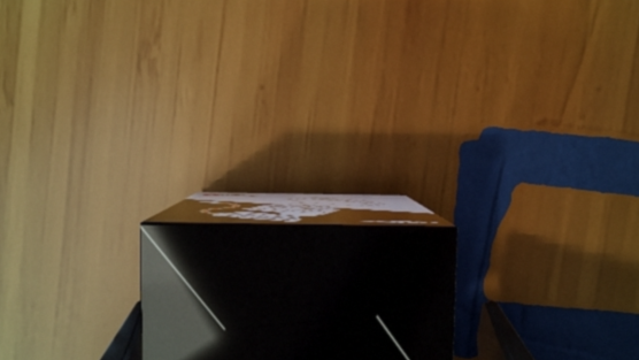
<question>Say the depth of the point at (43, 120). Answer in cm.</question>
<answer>17.0 cm.</answer>
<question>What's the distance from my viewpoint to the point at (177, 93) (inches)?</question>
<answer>6.7 in.</answer>
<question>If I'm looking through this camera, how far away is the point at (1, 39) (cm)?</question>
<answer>16.8 cm.</answer>
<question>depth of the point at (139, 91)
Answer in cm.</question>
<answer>17.0 cm.</answer>
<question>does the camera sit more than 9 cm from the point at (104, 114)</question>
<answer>Yep.</answer>
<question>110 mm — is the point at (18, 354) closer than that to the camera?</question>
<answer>Nope.</answer>
